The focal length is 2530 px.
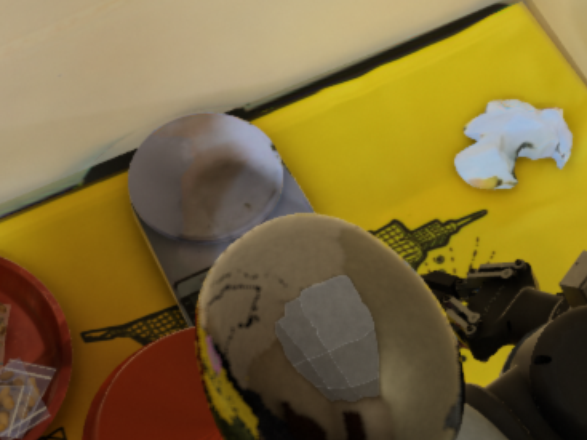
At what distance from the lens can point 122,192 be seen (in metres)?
2.455

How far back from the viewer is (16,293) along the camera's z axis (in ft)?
7.823

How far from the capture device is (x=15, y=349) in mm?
2359

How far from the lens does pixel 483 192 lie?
243.7 cm

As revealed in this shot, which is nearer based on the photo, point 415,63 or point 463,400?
point 463,400

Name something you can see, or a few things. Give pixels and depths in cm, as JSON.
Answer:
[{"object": "filled bag", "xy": [8, 404], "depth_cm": 228.4}, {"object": "crumpled white tissue", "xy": [546, 130], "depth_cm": 243.6}]

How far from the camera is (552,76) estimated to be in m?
2.509

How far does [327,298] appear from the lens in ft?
4.525

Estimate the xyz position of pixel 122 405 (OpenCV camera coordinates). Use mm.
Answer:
(-149, 161, 2197)

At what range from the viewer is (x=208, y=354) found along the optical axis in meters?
1.434

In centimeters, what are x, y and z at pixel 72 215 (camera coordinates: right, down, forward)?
(-21.3, -0.5, 244.3)

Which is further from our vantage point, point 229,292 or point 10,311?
point 10,311

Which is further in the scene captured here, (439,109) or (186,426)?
(439,109)

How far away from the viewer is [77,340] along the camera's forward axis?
7.759ft

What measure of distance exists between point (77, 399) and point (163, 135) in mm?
286

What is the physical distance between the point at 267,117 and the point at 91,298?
263mm

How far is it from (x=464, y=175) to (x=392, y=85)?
131mm

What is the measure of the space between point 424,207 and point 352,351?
106.7cm
